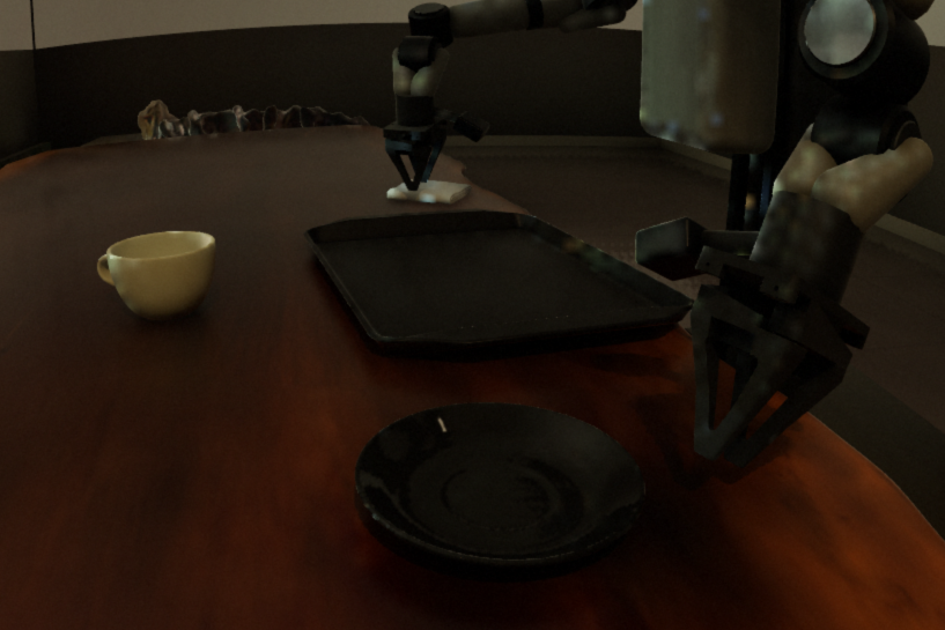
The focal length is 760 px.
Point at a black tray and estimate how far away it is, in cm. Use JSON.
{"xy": [494, 278], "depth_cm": 76.8}
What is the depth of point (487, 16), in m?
1.066
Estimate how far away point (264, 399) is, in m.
0.528
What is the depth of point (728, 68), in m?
0.652
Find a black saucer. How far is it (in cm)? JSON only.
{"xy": [443, 491], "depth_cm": 40.3}
